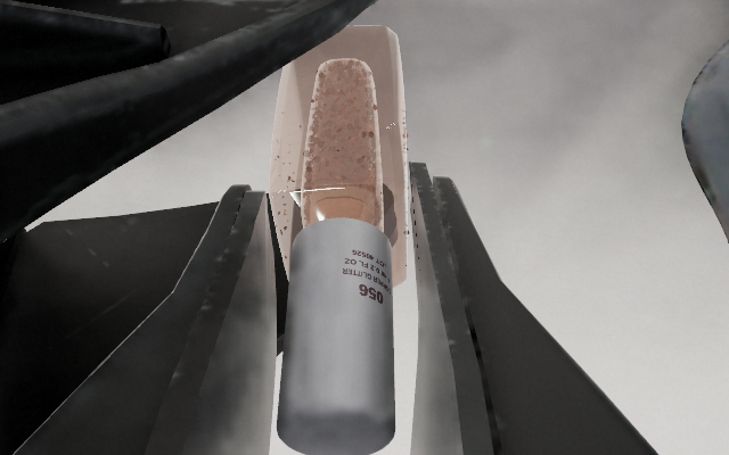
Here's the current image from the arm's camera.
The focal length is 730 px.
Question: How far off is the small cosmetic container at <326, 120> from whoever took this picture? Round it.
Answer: Roughly 4 inches.

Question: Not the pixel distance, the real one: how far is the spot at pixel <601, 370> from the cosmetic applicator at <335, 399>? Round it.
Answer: Best guess: 9 inches.

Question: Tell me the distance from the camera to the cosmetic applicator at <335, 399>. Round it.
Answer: It's 3 inches away.

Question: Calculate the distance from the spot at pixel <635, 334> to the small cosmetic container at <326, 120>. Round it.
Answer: That's roughly 8 inches.

